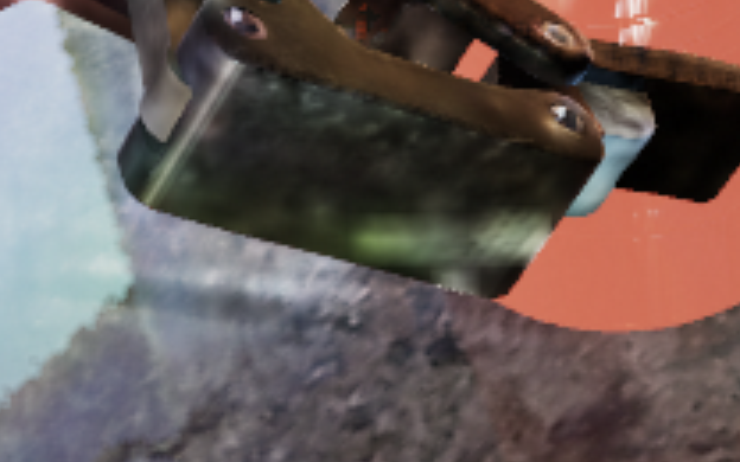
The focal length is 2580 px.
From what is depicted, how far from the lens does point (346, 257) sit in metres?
0.34

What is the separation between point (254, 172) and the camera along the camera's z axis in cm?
32.4

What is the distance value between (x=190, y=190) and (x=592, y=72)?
0.222 ft

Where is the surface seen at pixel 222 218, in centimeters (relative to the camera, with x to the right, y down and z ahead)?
(-1.9, -0.2, 32.8)

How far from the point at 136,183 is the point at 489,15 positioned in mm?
57

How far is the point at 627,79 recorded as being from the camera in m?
0.36

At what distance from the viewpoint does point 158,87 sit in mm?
321

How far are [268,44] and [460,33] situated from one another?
0.05 m

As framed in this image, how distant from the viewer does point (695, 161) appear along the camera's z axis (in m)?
0.38

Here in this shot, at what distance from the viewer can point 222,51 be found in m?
0.31

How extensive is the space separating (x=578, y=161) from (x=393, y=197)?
0.02 m

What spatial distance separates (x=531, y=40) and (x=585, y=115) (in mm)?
15

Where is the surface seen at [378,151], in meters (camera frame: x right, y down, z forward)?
(0.001, -0.010, 0.325)

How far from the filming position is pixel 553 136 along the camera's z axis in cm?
33.4

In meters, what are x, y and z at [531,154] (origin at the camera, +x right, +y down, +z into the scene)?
(0.021, -0.010, 0.331)

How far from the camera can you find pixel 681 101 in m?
0.37

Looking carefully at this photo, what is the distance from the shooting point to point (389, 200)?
332 millimetres
